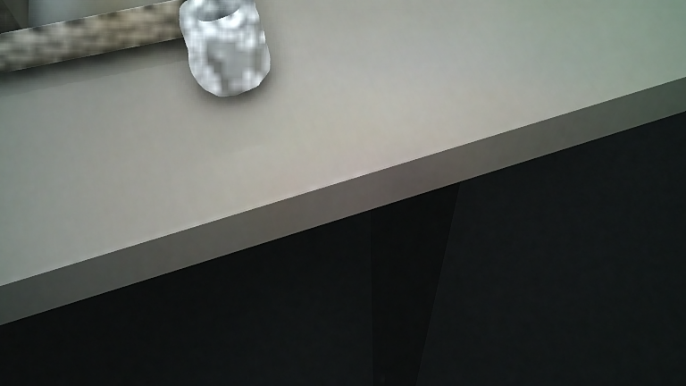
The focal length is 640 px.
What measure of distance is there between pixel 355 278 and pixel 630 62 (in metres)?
0.797

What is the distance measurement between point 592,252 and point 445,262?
217 millimetres

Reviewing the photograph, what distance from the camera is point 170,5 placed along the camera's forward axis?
0.165m

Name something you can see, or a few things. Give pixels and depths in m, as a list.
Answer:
- small cylinder (238,67): 0.153 m

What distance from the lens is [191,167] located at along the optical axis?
0.498ft

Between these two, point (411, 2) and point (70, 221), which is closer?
point (70, 221)

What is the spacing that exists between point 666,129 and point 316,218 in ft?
3.421

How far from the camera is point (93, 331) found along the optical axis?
91.8 cm

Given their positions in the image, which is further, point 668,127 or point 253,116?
point 668,127

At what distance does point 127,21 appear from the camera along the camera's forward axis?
164mm

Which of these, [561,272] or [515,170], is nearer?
[561,272]

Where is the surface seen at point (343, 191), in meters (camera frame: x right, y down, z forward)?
(0.000, 0.000, 0.152)

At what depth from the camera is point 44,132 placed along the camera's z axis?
0.159 metres

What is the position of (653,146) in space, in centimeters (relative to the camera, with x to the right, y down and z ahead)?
(49.9, -7.4, 103.1)

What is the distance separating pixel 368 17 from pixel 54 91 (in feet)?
0.277

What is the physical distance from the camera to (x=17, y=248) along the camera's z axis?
14.3 centimetres

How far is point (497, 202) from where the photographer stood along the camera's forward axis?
0.993m

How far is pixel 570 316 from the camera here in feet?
2.945
